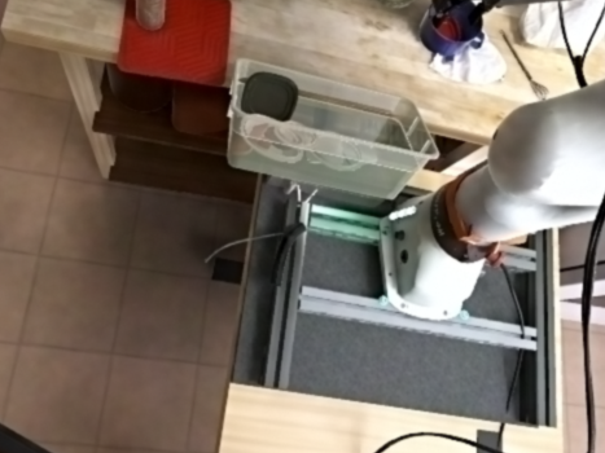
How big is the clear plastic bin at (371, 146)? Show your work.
Physical size ≈ 34.8 cm
Edge pixels: (228, 110), (438, 153)
Size in pixels = √((438 − 228)² + (153 − 110)²) = 214 px
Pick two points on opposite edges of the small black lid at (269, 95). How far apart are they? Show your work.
Physical size ≈ 10.1 cm
Edge pixels: (243, 89), (297, 102)
Size in pixels = √((297 − 243)² + (102 − 89)²) = 56 px
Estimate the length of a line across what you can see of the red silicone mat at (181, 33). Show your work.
Physical size ≈ 18.6 cm
Edge pixels: (123, 25), (229, 41)
Size in pixels = √((229 − 123)² + (41 − 25)²) = 107 px
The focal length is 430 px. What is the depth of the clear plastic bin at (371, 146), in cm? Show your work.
Distance from the camera = focal length × physical size ÷ size in pixels = 430 × 34.8 ÷ 214 = 69.9 cm
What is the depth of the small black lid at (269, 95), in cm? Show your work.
Distance from the camera = focal length × physical size ÷ size in pixels = 430 × 10.1 ÷ 56 = 77.6 cm
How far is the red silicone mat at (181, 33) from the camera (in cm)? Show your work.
Distance from the camera = focal length × physical size ÷ size in pixels = 430 × 18.6 ÷ 107 = 74.7 cm
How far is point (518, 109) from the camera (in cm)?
44.1
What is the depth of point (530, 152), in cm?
41.5
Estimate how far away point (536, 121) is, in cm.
41.3
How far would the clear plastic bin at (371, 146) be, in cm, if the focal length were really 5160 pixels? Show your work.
Distance from the camera = focal length × physical size ÷ size in pixels = 5160 × 34.8 ÷ 214 = 839.1 cm
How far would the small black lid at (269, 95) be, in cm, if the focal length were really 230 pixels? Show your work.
Distance from the camera = focal length × physical size ÷ size in pixels = 230 × 10.1 ÷ 56 = 41.5 cm
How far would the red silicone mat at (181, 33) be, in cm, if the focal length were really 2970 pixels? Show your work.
Distance from the camera = focal length × physical size ÷ size in pixels = 2970 × 18.6 ÷ 107 = 516.3 cm
